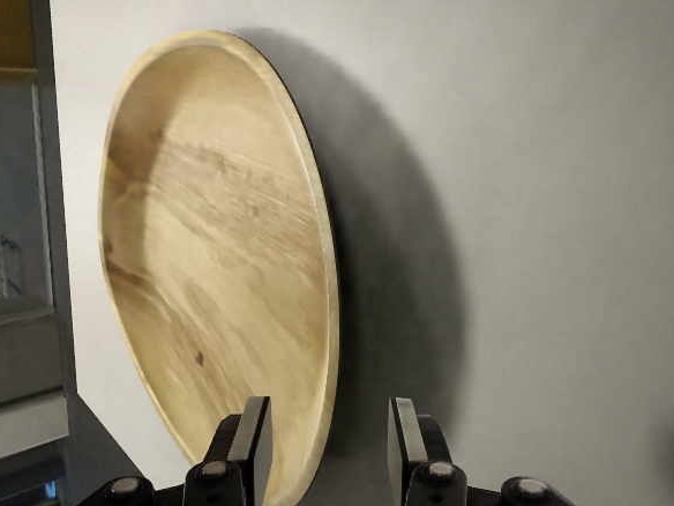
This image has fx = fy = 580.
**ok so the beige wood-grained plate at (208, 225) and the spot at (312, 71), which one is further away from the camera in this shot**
beige wood-grained plate at (208, 225)

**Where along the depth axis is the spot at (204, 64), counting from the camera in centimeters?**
29.6

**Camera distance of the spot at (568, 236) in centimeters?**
17.7

